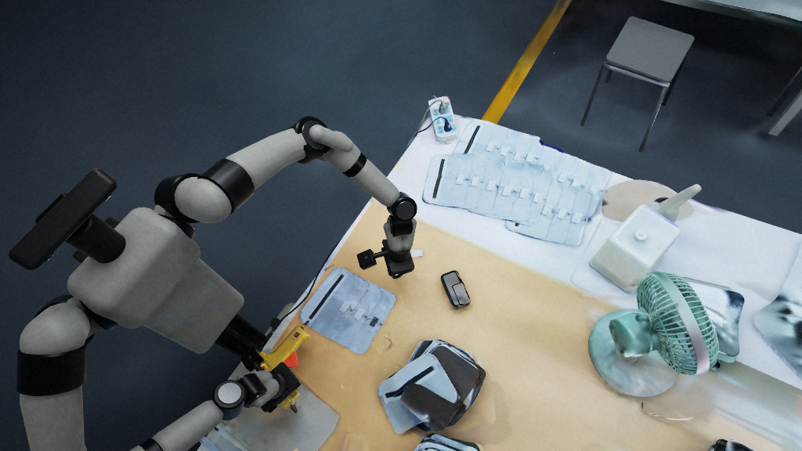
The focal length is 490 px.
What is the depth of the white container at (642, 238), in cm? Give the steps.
Real size ≈ 22.7 cm
Edge pixels: (607, 282), (662, 215)
Size in the image = sqrt((662 - 607)^2 + (282 - 215)^2) = 87 px
Distance from the camera = focal length * real size / size in the image = 490 * 22.7 / 87 = 127.9 cm
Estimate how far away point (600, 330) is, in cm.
125.9
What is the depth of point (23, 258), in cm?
71.5
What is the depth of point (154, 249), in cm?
86.7
